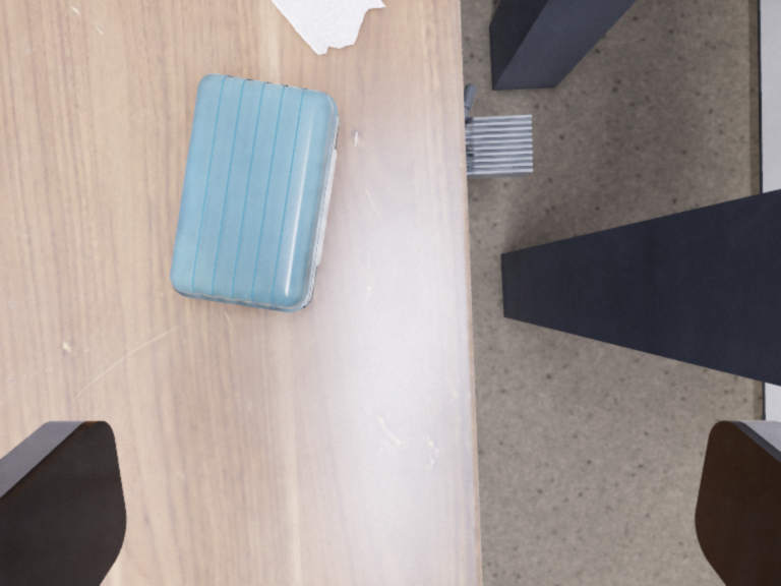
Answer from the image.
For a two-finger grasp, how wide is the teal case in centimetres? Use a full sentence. The teal case is roughly 7.6 cm across.
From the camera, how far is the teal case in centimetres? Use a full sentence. The camera's distance to the teal case comes out to 27.2 cm.
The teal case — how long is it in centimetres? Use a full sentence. Tip to tip, the teal case measures about 11.3 cm.
